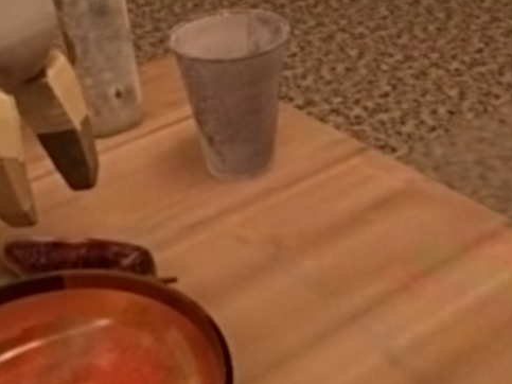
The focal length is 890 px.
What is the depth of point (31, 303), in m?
0.578
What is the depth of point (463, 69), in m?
1.896
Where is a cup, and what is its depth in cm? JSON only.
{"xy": [245, 41], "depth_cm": 75.1}
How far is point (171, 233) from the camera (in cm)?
69.0
